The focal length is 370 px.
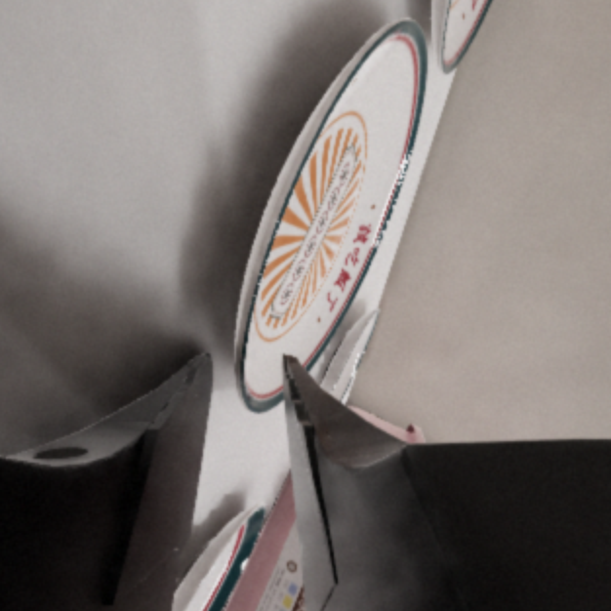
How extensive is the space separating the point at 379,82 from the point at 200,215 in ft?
0.346

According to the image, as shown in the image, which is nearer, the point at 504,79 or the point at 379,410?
the point at 504,79

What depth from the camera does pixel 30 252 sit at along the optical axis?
5.9cm

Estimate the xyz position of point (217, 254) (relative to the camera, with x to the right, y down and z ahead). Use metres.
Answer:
(-0.030, -0.018, 0.116)

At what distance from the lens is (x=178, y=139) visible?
7.9 cm

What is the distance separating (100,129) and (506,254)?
54.9cm

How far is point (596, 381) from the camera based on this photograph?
2.001 feet

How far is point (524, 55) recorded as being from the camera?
35.9cm

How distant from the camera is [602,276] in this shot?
1.600 ft

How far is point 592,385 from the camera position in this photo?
0.619 meters

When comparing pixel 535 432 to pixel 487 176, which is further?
pixel 535 432

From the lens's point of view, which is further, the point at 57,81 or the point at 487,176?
the point at 487,176

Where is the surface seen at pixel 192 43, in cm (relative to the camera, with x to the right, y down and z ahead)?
(-2.5, -5.6, 7.0)

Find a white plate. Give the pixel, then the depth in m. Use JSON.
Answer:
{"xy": [285, 262], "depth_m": 0.155}

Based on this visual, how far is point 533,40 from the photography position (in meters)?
0.348

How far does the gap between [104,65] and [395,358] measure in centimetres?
78.9

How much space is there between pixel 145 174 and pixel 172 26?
2.9 centimetres

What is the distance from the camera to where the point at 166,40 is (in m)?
0.064
